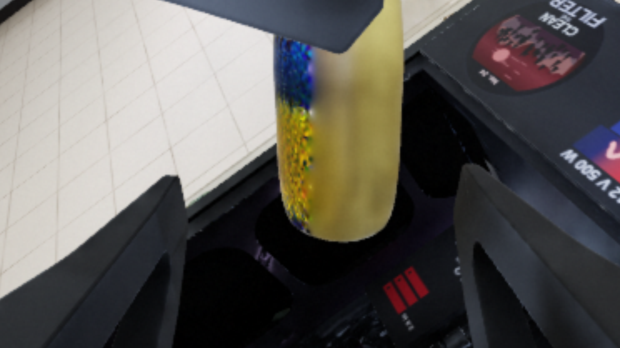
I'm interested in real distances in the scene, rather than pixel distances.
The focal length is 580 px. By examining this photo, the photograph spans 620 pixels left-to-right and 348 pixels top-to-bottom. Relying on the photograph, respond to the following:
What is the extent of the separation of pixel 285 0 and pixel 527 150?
21.7 centimetres

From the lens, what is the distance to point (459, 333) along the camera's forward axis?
1.409 ft

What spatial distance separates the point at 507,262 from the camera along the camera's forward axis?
0.284 feet

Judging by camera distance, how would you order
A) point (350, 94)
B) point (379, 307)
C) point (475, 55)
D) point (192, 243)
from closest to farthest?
point (350, 94), point (475, 55), point (192, 243), point (379, 307)

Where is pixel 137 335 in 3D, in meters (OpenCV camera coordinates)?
(-0.029, 0.027, 0.102)

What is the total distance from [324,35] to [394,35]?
1.8 centimetres

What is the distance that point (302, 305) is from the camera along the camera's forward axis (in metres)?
0.492

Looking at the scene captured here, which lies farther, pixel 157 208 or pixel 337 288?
pixel 337 288

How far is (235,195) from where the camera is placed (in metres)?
0.395

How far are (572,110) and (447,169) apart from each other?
0.719 feet

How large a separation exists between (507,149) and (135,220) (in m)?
0.258

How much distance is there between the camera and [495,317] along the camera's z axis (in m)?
0.099

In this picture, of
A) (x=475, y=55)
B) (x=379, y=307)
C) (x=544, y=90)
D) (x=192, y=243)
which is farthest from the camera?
(x=379, y=307)

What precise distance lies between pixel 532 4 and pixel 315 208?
27.9 cm

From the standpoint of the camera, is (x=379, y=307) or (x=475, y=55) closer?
(x=475, y=55)

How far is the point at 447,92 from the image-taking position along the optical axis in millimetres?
356

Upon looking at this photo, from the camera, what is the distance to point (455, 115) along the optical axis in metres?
0.474

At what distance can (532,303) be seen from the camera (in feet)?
0.257

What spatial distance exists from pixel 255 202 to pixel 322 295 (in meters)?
0.125

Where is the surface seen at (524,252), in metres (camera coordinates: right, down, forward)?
(0.029, 0.011, 0.080)

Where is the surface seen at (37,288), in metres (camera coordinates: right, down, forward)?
(-0.034, 0.014, 0.074)

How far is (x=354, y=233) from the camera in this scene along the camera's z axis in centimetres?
13.8
